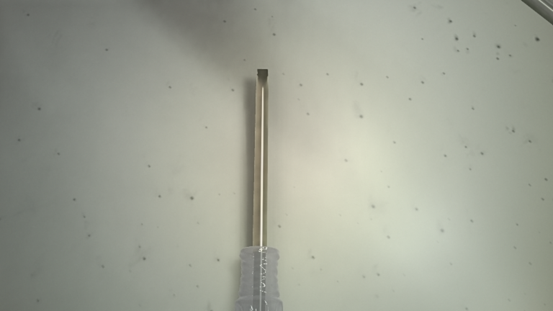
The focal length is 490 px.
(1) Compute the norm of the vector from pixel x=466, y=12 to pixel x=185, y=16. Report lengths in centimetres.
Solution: 12.4 centimetres
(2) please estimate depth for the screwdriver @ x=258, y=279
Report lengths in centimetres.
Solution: 15.4 centimetres
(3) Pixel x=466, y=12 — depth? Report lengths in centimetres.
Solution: 21.9 centimetres
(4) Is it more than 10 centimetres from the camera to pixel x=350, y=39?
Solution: Yes
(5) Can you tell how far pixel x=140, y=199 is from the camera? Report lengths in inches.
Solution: 6.9 inches
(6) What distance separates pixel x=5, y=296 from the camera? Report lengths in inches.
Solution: 6.3 inches
